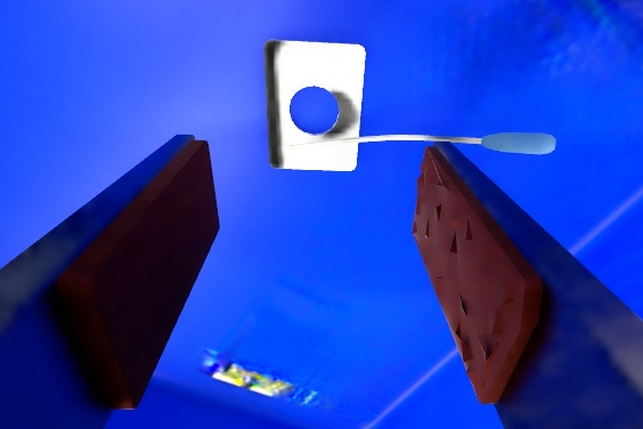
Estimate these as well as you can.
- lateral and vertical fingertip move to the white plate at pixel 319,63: 0.1 centimetres to the right and 2.0 centimetres up
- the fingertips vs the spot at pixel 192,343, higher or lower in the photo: higher
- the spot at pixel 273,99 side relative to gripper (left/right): left
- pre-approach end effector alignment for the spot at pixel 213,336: 5.0 centimetres to the left and 9.5 centimetres down
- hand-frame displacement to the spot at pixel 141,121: 5.5 centimetres to the left, 0.3 centimetres up and 4.3 centimetres forward
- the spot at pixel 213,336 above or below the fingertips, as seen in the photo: below
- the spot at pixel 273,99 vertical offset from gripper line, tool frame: 1.0 centimetres up
